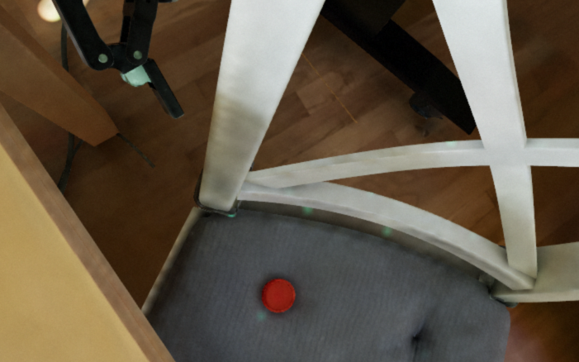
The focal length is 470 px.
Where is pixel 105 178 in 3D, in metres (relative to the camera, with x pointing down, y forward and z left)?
(-0.003, 0.898, 0.343)

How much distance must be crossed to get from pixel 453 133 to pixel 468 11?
89.6 cm

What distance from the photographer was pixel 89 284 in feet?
0.599

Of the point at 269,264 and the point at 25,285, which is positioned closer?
the point at 25,285

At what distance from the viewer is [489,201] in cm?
101.6

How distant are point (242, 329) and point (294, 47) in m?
0.332

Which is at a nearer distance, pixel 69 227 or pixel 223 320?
pixel 69 227

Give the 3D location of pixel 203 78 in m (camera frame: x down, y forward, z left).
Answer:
(-0.201, 0.943, 0.167)

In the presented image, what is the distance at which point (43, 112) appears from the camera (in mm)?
632

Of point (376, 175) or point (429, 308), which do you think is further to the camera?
point (376, 175)

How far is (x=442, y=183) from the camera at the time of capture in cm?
100.3

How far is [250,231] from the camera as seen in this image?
459 mm

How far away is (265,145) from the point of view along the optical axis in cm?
95.0

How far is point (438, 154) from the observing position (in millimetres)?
308

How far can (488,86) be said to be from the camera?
8.77 inches

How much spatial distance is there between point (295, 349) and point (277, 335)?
22mm

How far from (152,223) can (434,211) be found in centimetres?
58.1

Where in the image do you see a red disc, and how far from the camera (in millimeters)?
(272, 292), 460 millimeters
